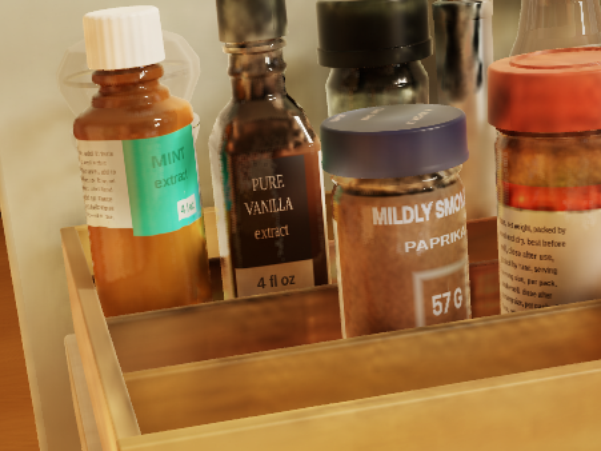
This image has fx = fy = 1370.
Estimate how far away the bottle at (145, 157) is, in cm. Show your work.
True size ≈ 4.4 cm
Endpoints: (80, 167), (195, 150)
Size in the image = √((195 - 80)² + (167 - 150)²) = 116 px
Depth = focal length × true size / size in the image = 1370 × 4.4 / 116 = 52.0 cm
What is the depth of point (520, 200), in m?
0.473
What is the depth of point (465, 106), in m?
0.577
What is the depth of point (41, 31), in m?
0.608
